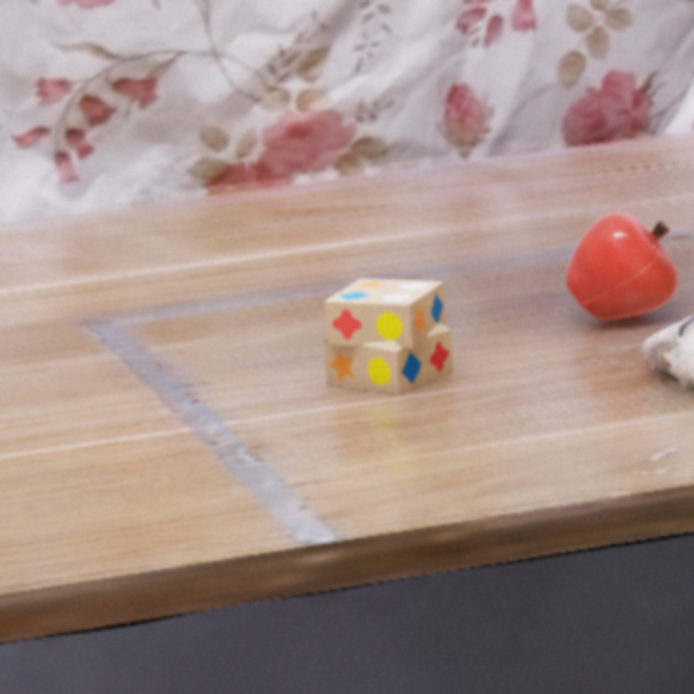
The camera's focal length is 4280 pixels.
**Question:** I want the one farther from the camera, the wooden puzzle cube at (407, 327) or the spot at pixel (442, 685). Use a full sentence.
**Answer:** Of the wooden puzzle cube at (407, 327) and the spot at pixel (442, 685), the one farther from the camera is the spot at pixel (442, 685).

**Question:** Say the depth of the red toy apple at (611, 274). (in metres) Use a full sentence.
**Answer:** In camera coordinates, the red toy apple at (611, 274) has a depth of 2.33 m.

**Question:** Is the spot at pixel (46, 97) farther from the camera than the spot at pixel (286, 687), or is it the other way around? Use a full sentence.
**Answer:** Of the pair the spot at pixel (46, 97) and the spot at pixel (286, 687), the one farther out is the spot at pixel (286, 687).

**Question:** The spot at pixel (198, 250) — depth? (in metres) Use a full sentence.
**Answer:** The z-distance from the camera to the spot at pixel (198, 250) is 2.58 m.

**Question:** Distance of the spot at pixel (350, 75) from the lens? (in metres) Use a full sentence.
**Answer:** The z-distance from the camera to the spot at pixel (350, 75) is 2.71 m.

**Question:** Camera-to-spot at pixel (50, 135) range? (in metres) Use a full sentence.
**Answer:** The z-distance from the camera to the spot at pixel (50, 135) is 2.68 m.

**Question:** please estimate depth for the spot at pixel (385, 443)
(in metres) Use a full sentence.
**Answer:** The camera sees the spot at pixel (385, 443) at a depth of 2.15 m.

